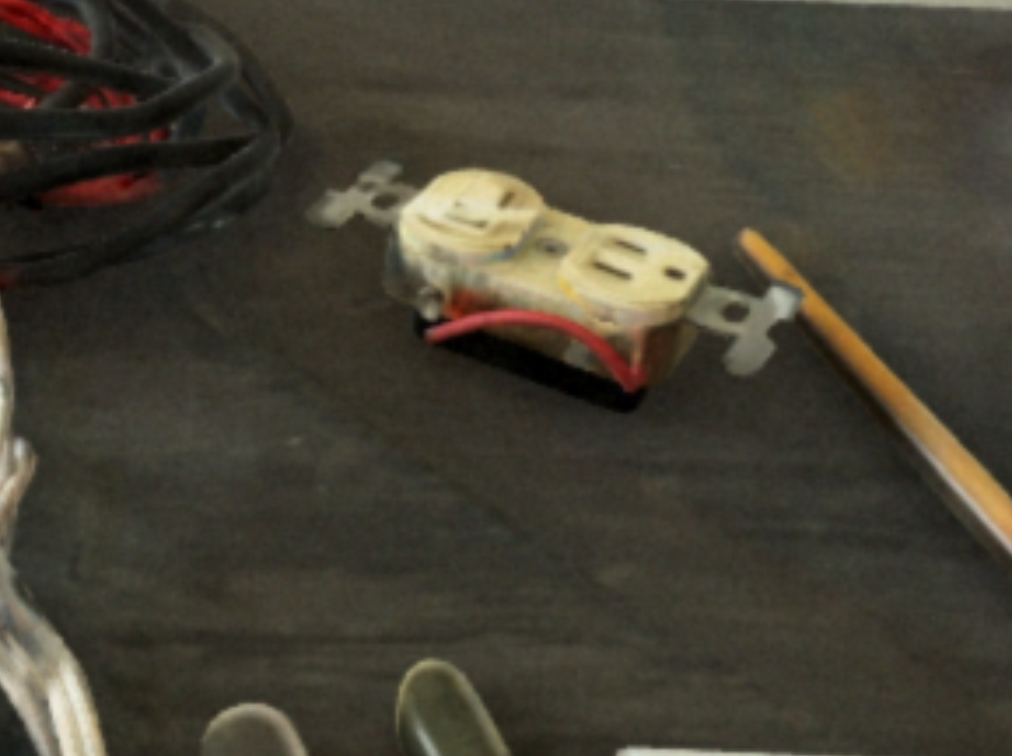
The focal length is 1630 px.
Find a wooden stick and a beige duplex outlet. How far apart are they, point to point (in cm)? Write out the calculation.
Wooden stick: pixel (950, 463), depth ≈ 35.0 cm
Beige duplex outlet: pixel (477, 292), depth ≈ 36.1 cm
Gap across the image ≈ 10.7 cm
Depth gap = 36.1 − 35.0 = 1.1 cm
Distance = √(gap across the image² + depth gap²) = √(10.7² + 1.1²) = 10.8 cm
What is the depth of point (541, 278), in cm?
35.7
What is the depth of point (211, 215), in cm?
41.6
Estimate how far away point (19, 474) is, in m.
0.323
